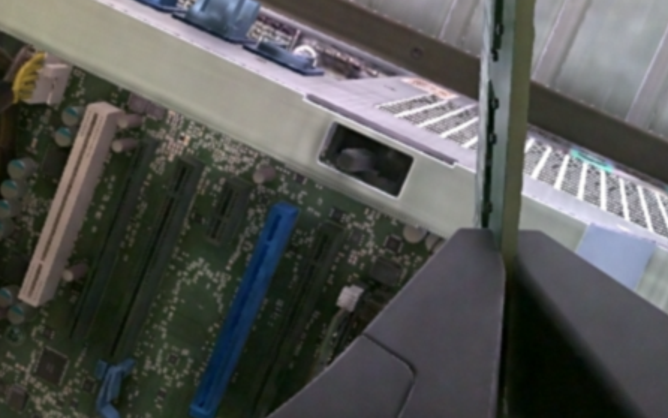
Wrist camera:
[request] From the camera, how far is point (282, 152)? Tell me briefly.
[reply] 8.4 inches from the camera.
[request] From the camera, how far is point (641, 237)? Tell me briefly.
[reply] 8.2 inches from the camera.
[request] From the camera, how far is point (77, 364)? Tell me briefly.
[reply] 16.1 inches from the camera.
